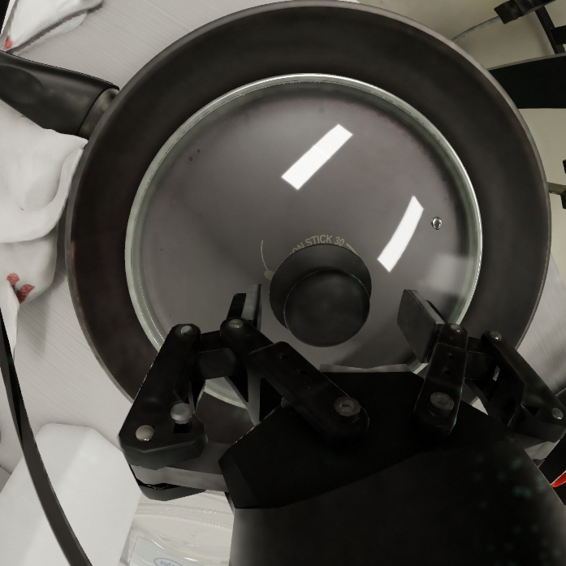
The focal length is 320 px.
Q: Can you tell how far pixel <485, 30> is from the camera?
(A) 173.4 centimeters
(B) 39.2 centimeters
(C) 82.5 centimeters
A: C
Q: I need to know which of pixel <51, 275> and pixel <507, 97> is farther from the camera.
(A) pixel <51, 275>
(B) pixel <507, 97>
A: A
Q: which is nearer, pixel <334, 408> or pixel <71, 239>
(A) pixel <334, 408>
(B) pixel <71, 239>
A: A
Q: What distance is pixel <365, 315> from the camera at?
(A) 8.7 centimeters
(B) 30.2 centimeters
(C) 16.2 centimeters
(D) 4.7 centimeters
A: C
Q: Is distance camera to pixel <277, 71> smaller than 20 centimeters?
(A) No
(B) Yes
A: B
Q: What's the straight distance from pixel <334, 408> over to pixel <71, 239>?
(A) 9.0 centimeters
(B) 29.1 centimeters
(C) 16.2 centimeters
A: C
